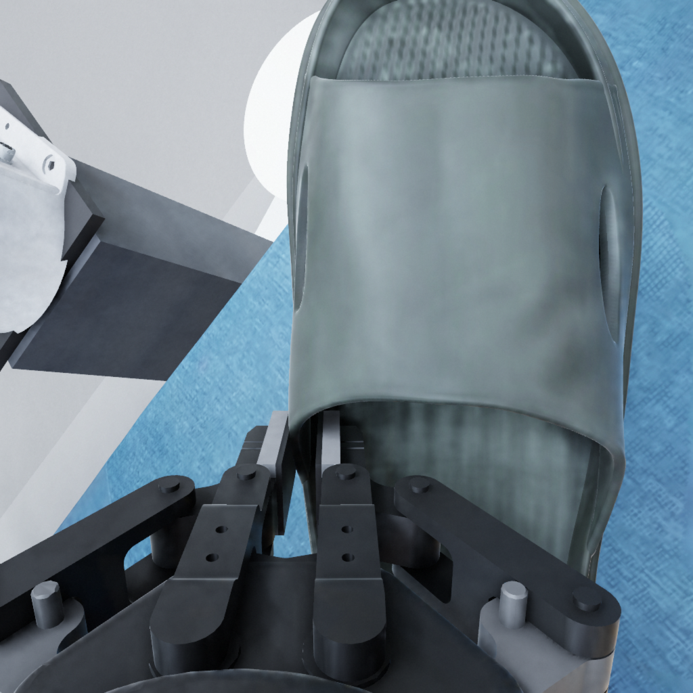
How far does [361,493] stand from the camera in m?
0.152

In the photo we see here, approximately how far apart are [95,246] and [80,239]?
0.012 meters

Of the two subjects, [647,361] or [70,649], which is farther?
[647,361]

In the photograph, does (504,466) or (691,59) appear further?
(691,59)

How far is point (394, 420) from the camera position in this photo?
211 millimetres

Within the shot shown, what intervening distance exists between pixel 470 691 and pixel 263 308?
32.2cm

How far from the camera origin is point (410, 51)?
0.203m

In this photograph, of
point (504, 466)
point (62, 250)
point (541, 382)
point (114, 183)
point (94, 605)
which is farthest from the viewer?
point (114, 183)

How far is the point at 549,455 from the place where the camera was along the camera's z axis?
0.202m

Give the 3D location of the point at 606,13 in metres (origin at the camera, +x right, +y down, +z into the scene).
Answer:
(0.129, -0.166, 0.316)

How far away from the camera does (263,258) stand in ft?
1.340

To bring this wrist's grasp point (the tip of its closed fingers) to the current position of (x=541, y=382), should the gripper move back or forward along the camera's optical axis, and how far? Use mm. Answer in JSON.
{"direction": "back", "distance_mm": 42}

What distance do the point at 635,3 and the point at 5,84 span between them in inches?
20.45

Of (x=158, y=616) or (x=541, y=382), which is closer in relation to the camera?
(x=158, y=616)

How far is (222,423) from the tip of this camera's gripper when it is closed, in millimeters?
222

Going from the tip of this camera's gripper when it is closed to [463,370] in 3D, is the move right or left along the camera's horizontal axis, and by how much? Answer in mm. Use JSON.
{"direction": "right", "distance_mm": 41}

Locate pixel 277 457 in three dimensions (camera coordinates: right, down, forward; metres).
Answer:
(-0.018, 0.030, 0.171)

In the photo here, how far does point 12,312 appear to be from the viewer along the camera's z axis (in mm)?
497

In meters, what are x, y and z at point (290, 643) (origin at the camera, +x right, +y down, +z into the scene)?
(-0.010, 0.051, 0.109)

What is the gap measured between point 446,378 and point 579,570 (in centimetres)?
8.9

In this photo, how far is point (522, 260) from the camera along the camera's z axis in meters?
0.163

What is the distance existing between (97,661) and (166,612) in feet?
0.048

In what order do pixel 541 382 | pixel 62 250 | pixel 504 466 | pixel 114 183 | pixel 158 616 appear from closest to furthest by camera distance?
pixel 158 616
pixel 541 382
pixel 504 466
pixel 62 250
pixel 114 183

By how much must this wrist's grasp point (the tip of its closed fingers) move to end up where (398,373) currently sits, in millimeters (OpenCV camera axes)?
(26, -25, -40)

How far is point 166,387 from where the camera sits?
17.21 inches

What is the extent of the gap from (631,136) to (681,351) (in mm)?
130

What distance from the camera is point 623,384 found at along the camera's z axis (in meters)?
0.193
